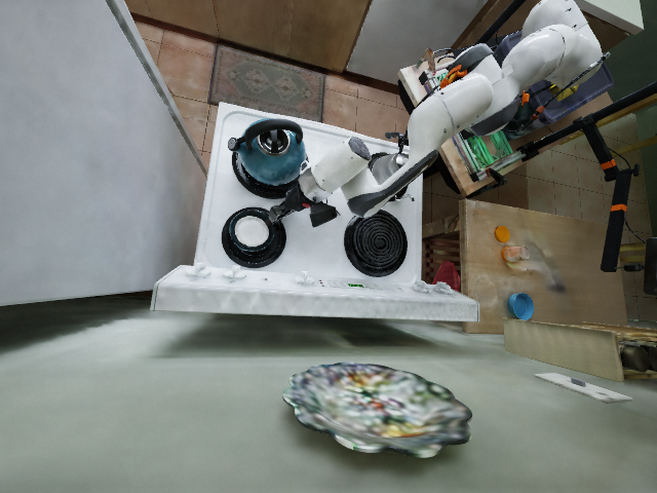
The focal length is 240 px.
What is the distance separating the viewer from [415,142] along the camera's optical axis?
58.1cm

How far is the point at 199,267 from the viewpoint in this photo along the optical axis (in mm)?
514

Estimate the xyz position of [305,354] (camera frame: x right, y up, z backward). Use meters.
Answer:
(-0.052, -0.242, -0.535)

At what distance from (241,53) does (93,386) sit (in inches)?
83.93

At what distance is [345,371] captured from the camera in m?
0.38

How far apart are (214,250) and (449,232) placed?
98.9cm

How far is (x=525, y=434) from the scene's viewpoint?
0.28 m

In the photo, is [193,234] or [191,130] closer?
[193,234]

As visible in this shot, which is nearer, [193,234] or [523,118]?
[523,118]

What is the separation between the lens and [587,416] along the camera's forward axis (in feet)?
1.11

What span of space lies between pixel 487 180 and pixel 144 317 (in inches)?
57.28

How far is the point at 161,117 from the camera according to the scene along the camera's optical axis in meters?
0.86

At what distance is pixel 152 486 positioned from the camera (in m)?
0.18

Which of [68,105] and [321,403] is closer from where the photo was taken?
[321,403]

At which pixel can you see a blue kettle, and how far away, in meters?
(261, 166), 0.673 meters

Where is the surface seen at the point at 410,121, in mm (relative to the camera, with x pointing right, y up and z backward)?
(203, 310, -595)

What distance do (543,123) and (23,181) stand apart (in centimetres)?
149.0

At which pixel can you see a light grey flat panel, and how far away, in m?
[123, 22], 0.615 m

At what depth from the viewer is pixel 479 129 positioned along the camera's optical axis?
0.64 m
